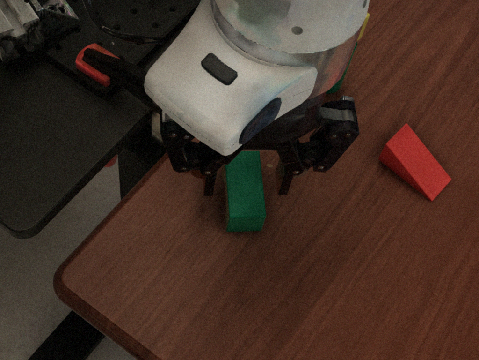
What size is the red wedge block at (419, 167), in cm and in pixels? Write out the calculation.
True span ≈ 6.4 cm
Endpoints: (390, 139), (442, 190)
Span in pixels = √((442 − 390)² + (190 − 139)²) = 73 px
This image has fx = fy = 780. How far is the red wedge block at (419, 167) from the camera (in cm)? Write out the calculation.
Depth = focal length × true span ÷ span in pixels = 780 × 6.4 ÷ 73 = 68.4 cm
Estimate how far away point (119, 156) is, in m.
1.081
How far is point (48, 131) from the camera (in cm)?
66.8
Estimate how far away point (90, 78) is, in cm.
68.5
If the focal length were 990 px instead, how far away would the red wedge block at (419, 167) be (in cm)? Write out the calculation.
Depth = focal length × true span ÷ span in pixels = 990 × 6.4 ÷ 73 = 86.8 cm
